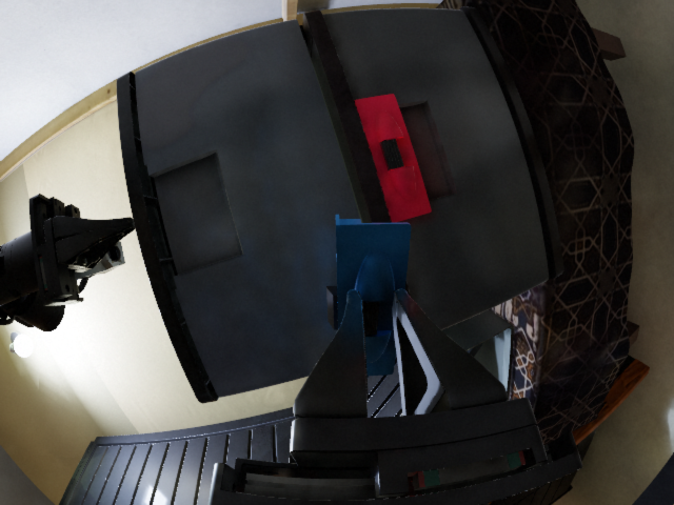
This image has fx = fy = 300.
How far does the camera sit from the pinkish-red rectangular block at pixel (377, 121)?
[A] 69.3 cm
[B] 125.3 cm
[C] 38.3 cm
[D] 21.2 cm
[D]
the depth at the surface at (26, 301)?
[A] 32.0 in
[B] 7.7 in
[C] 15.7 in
[B]
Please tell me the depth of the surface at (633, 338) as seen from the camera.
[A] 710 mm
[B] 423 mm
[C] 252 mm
[B]
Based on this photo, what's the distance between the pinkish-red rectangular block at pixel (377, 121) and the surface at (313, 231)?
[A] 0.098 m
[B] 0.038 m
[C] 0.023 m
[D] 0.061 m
[A]
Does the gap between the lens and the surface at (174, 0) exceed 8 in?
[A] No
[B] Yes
[B]
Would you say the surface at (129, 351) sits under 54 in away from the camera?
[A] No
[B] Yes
[B]
